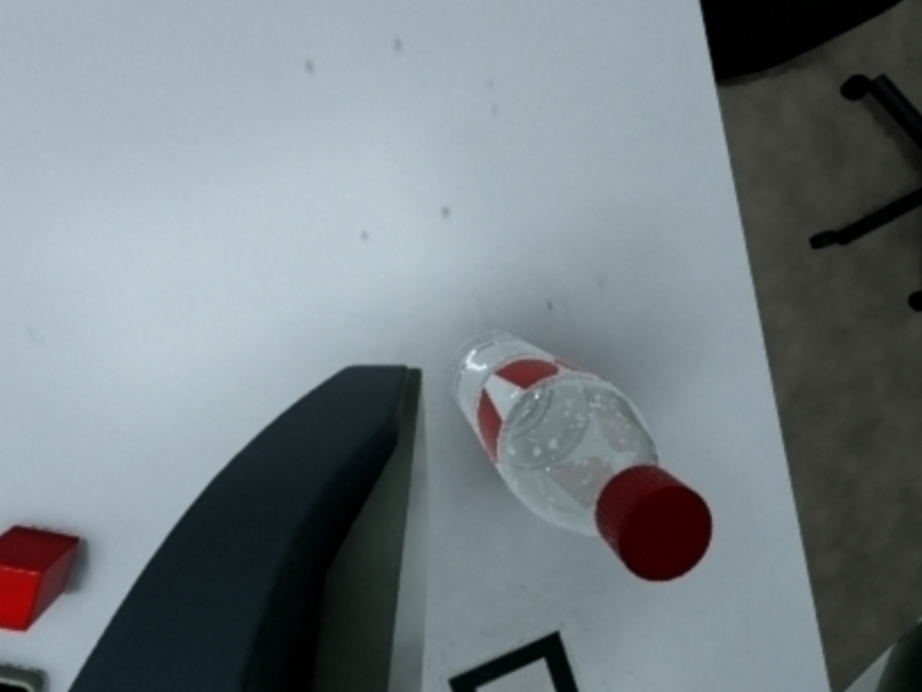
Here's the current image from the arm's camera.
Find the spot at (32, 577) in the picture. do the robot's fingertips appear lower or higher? higher
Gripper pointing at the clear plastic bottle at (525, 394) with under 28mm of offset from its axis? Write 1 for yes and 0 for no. 0
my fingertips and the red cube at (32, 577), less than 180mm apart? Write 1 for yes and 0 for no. 0
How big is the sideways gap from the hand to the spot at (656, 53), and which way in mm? 135 to the right
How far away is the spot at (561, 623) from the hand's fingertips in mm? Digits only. 353
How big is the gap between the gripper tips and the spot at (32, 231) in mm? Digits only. 332
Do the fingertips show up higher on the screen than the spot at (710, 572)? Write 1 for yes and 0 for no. 1
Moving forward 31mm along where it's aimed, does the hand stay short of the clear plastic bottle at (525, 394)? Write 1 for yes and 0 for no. 1
